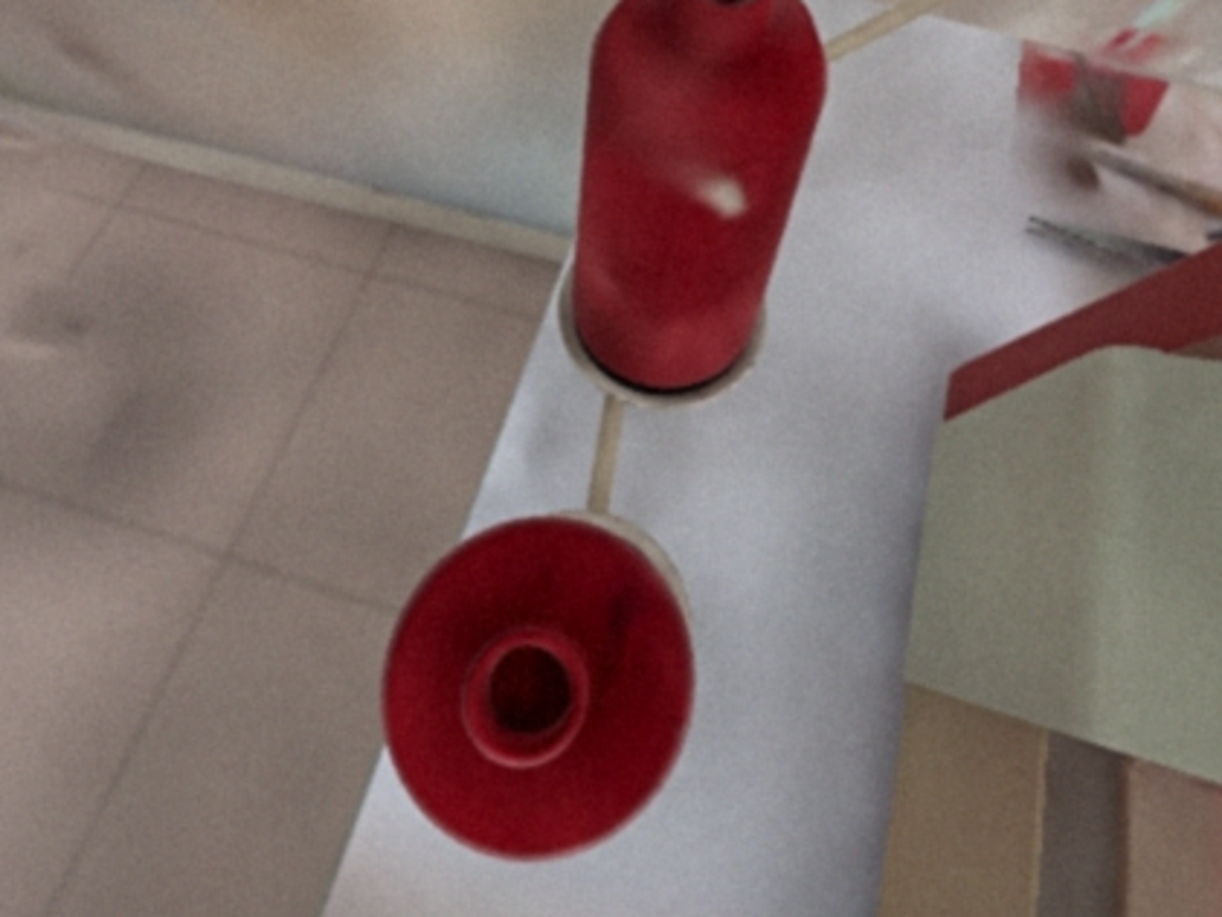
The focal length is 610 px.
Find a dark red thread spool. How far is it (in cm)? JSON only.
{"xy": [654, 221], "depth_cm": 14.6}
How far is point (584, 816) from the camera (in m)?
0.098
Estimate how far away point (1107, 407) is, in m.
0.212
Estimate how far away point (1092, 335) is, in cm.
24.4
